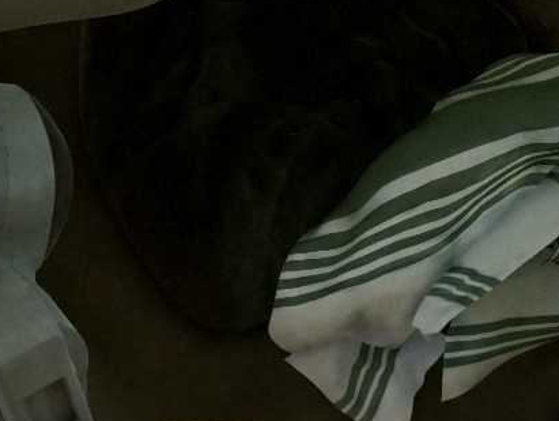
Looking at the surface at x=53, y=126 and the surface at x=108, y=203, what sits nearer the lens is the surface at x=53, y=126.
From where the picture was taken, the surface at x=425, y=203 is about 0.746 m away.
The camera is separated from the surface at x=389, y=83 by 0.832 m.
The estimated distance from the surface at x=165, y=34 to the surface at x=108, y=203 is 0.146 m.
